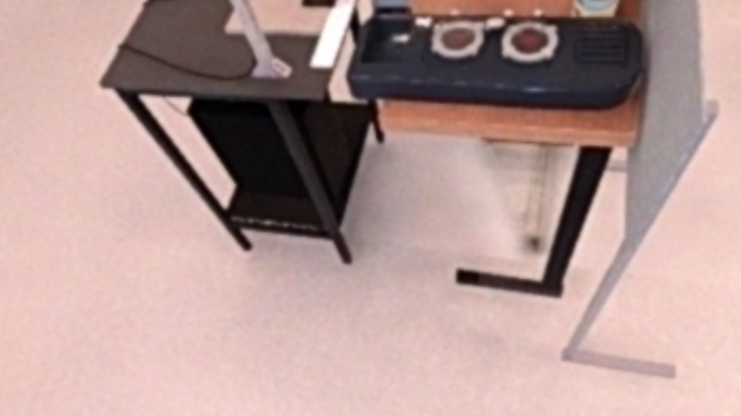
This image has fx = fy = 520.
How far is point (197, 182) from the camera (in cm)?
132.3
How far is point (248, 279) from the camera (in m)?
1.60
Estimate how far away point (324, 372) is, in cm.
142.8
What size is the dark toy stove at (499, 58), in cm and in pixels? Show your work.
Actual size ≈ 44.6 cm
Opposite edges: (352, 53), (643, 64)
Apparent size = √((643 - 352)² + (64 - 53)²) = 291 px
